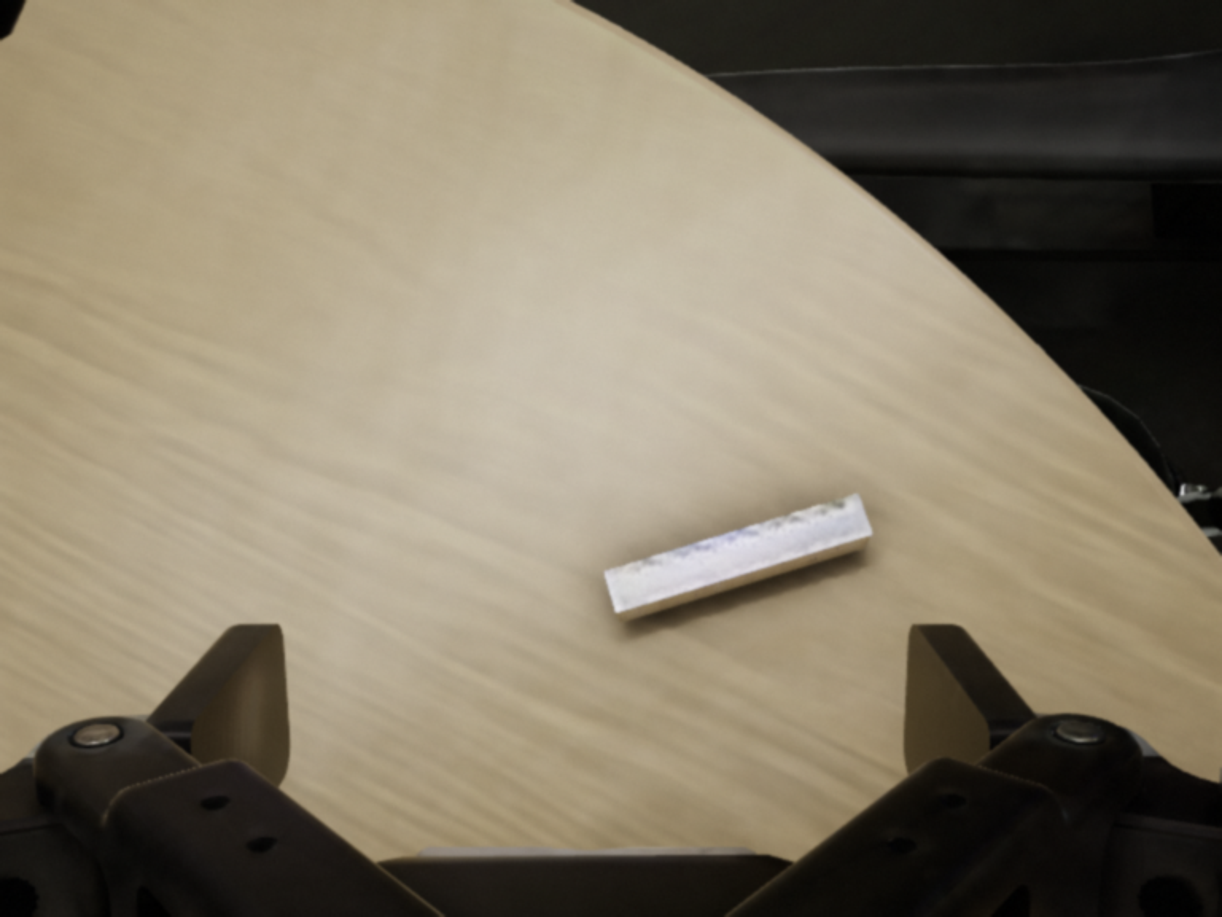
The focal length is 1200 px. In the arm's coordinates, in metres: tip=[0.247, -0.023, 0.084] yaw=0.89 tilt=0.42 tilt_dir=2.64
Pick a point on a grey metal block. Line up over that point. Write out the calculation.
Grey metal block: at (692, 562)
Where the gripper would land: (635, 680)
Offset right in the image ≈ 0.013 m
Offset up in the image ≈ 0.025 m
Image right, in the arm's axes = (cos(yaw), sin(yaw)) = (cos(0.89), sin(0.89)) = (0.629, 0.777)
Image up, in the arm's axes = (-sin(yaw), cos(yaw)) = (-0.777, 0.629)
Move = offset right × image right + offset up × image up = 0.013 × (0.629, 0.777) + 0.025 × (-0.777, 0.629) = (-0.011, 0.026) m
Goal = tip + move = (0.247, -0.023) + (-0.011, 0.026) = (0.236, 0.003) m
Distance to move = √((-0.011)² + 0.026²) = 0.028 m
Already lined up (within 0.02 m)? 0.028 ≥ 0.02, so no
